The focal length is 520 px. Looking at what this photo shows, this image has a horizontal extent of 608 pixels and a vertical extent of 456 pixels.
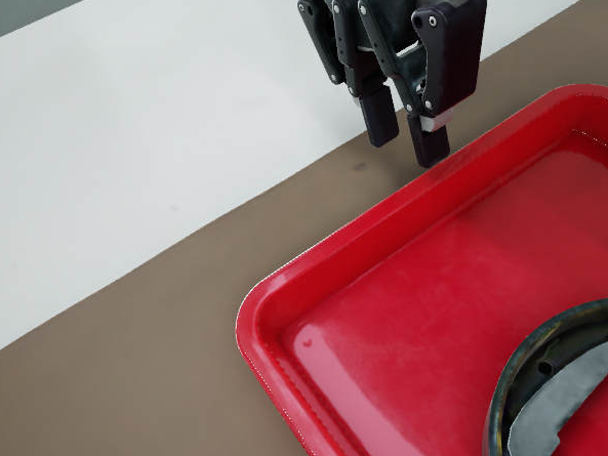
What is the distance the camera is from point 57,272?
0.406m

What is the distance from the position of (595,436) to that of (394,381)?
0.352 feet

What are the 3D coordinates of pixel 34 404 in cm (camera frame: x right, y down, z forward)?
(-17.4, 11.4, 33.6)

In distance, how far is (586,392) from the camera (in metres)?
0.263

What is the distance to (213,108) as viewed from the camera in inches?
19.82

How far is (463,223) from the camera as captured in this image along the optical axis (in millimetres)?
365

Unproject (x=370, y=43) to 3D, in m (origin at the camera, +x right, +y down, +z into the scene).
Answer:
(0.038, -0.104, 0.292)

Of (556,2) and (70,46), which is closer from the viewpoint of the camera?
(556,2)

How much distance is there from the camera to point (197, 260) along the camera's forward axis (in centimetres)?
38.8

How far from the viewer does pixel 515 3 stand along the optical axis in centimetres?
53.2

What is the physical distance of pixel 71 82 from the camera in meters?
0.573

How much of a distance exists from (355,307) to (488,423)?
111 mm

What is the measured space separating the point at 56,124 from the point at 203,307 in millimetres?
294

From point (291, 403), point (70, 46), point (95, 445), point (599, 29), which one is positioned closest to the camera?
point (291, 403)

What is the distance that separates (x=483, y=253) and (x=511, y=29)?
27.9cm

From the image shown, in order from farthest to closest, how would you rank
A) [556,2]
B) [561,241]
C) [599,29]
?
1. [556,2]
2. [599,29]
3. [561,241]

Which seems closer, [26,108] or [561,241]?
[561,241]

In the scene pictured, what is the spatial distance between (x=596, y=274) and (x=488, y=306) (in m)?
0.072

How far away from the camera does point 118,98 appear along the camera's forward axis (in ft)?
1.769

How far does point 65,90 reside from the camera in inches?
22.24

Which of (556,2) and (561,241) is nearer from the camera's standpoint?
(561,241)

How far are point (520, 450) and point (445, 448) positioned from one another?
4.0 centimetres

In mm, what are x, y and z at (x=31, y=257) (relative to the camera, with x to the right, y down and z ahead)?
(-219, 24, 420)
